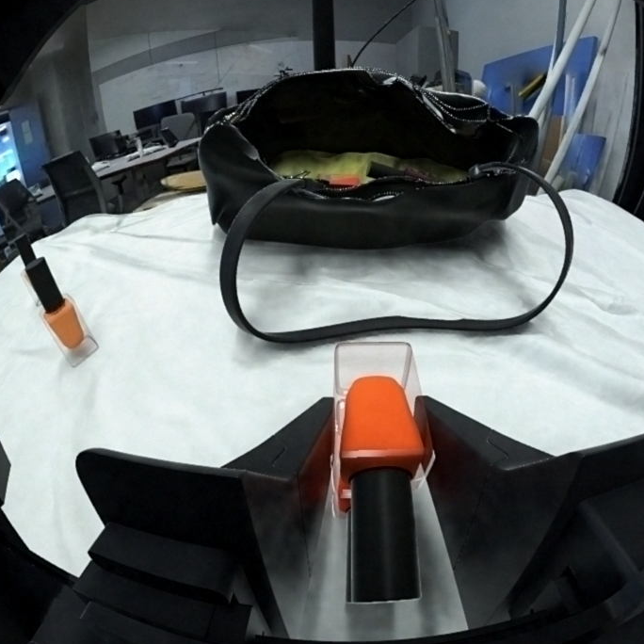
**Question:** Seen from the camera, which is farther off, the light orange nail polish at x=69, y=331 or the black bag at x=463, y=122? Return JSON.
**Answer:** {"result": "black bag"}

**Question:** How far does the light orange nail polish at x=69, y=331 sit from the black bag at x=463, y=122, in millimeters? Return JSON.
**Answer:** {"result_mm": 360}

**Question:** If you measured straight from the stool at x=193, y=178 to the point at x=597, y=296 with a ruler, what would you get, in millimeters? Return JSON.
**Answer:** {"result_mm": 1935}

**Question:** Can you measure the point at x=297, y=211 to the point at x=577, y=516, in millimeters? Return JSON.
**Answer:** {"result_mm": 261}

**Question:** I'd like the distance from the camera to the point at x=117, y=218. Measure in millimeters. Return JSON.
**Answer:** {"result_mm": 452}

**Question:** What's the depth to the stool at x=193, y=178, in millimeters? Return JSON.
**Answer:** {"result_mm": 1662}

